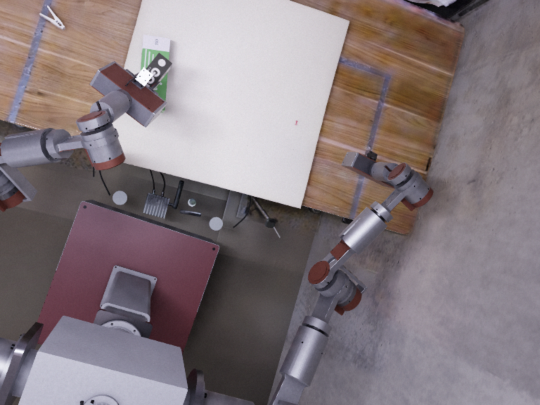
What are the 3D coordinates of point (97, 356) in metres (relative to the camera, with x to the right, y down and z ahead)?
(-0.335, 0.298, 0.964)

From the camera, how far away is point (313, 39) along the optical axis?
1551 mm

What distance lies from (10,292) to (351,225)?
5.476 feet

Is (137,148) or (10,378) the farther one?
(137,148)

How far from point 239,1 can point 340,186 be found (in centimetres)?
65.0

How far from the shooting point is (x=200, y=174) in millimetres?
1483

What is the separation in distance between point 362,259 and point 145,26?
3.767 ft

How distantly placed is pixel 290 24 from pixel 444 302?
947mm

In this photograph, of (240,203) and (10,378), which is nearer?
(10,378)

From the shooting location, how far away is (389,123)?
5.359 ft

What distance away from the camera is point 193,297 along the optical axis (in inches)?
80.81

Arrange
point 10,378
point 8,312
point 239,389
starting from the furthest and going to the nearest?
point 239,389 → point 8,312 → point 10,378

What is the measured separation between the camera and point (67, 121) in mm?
1406

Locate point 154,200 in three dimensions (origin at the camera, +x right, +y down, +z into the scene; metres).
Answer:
(-0.457, -0.010, 1.961)

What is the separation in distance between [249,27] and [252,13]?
0.045 metres

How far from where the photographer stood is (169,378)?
3.199ft

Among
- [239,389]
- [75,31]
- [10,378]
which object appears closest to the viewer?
[10,378]

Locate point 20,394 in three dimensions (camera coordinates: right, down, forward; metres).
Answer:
(-0.475, 0.364, 0.944)

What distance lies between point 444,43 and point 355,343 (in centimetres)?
109.6

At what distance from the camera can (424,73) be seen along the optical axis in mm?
1657

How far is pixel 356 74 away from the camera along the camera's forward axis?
1.602 meters

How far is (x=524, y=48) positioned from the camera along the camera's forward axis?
1383 mm
